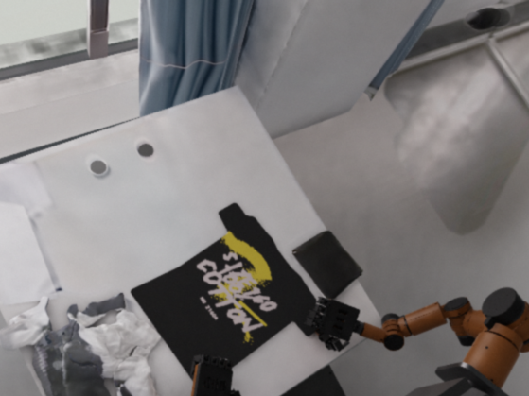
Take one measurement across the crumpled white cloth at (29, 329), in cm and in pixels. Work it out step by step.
Real size ~ 10.8 cm
Endpoints: (19, 314), (38, 342)
Size in the image = sqrt((38 - 19)**2 + (342 - 314)**2) = 34 px
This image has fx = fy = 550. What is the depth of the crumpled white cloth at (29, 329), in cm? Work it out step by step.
Distance = focal length * real size / size in the image = 550 * 10.8 / 34 = 174.7 cm
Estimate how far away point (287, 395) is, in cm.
235.9
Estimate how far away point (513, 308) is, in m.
1.690
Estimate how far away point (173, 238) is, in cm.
209.7
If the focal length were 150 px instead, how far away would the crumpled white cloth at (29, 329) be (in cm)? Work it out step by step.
Distance = focal length * real size / size in the image = 150 * 10.8 / 34 = 47.6 cm
